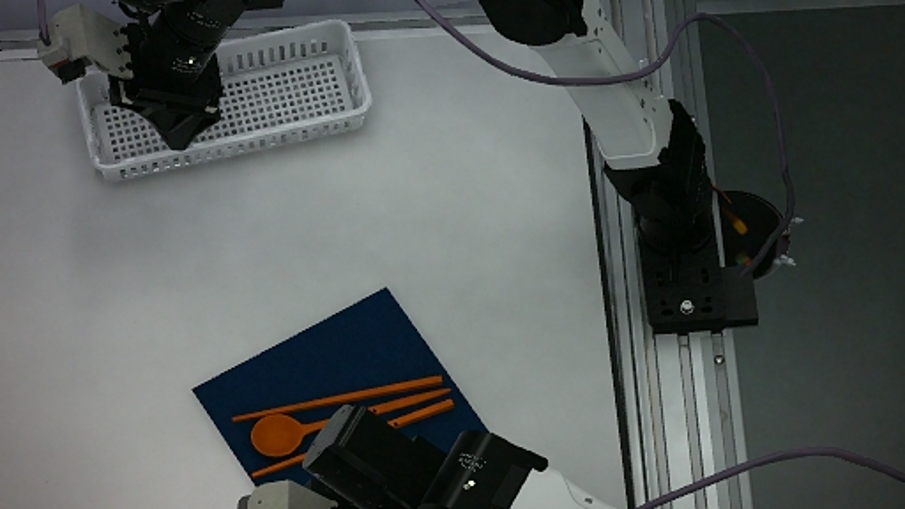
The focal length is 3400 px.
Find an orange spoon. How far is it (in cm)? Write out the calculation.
Pixel: (287, 437)
Endpoints: (286, 454), (290, 417)
Apparent span = sqrt((290 - 286)^2 + (454 - 417)^2) = 37 px
Real span ≈ 3.4 cm
Distance = focal length * real span / apparent span = 3400 * 3.4 / 37 = 312.4 cm
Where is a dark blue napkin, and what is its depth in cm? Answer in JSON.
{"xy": [333, 361], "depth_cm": 300.8}
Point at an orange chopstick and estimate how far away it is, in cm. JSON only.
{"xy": [435, 409], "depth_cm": 297.2}
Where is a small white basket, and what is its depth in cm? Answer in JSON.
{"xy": [154, 165], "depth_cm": 311.5}
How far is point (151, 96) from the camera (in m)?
2.91
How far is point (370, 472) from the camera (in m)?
2.44
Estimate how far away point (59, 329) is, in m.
3.03
